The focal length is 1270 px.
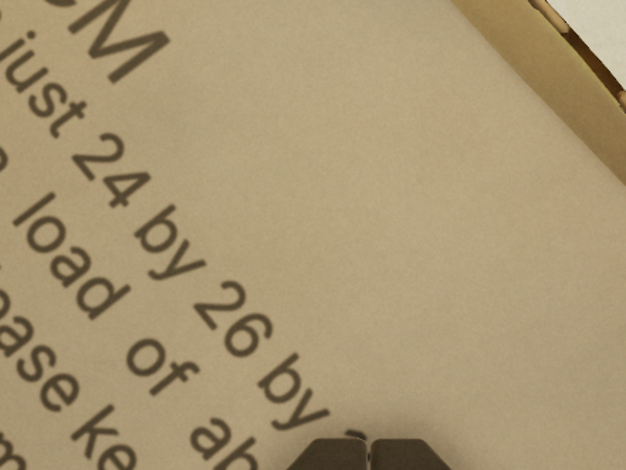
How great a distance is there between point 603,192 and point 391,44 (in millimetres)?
24

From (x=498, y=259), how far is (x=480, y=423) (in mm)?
15

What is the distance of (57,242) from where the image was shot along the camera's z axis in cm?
11.4

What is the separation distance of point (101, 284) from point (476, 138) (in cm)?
3.7

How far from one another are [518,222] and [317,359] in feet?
0.073

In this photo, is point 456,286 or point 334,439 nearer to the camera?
point 334,439

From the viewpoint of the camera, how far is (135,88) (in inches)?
4.58

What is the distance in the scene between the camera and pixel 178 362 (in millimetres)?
113

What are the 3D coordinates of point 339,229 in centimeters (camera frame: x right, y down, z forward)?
(0.2, -0.1, 11.6)

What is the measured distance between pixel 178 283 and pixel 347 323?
0.016 m

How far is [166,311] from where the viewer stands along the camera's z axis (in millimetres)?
114

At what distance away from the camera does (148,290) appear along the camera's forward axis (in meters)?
0.114

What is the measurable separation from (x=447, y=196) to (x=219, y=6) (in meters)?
0.028

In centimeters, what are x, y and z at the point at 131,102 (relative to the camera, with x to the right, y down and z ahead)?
(-1.7, -1.2, 11.6)

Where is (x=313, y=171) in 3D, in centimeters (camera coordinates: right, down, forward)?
(0.0, -0.6, 11.6)

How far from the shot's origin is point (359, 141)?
0.383ft

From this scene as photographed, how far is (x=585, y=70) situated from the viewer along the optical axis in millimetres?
117

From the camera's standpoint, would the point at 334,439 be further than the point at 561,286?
No

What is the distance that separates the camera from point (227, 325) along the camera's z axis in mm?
114

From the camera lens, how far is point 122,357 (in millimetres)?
113
